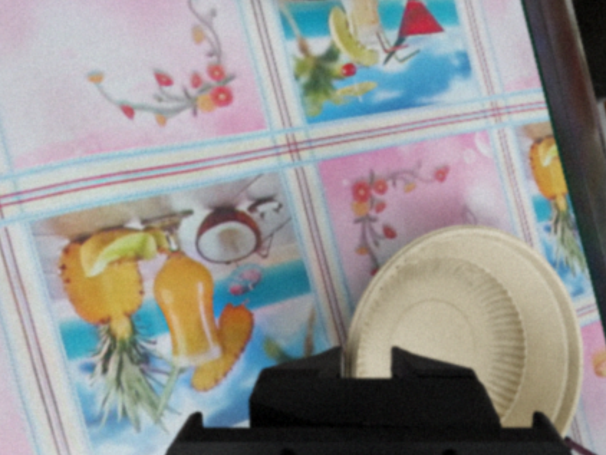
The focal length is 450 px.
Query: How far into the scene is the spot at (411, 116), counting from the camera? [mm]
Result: 289
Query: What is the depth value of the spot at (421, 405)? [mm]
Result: 121
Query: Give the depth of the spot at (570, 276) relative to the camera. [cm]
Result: 30.3
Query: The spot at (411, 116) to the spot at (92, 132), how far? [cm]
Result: 18.1
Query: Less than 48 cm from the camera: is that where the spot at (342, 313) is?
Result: yes
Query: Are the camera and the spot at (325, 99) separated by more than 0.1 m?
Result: yes
